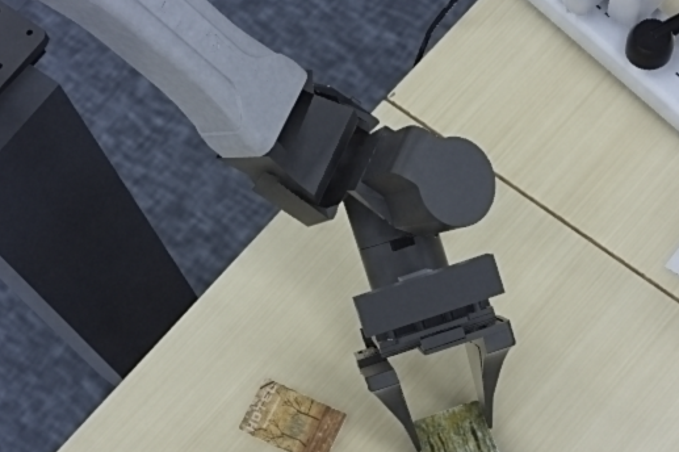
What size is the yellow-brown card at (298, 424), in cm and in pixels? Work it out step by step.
Physical size: about 7.3 cm
Opposite edges: (251, 402), (334, 441)
Size in the image = sqrt((334 - 251)^2 + (441 - 402)^2) = 92 px
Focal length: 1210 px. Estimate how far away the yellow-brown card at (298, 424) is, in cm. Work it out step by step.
Depth = focal length * physical size / size in the image = 1210 * 7.3 / 92 = 96.0 cm
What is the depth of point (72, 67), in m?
1.942
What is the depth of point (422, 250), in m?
0.812
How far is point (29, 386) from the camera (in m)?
1.770
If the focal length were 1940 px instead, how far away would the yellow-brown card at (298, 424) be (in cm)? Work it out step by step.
Depth = focal length * physical size / size in the image = 1940 * 7.3 / 92 = 153.9 cm
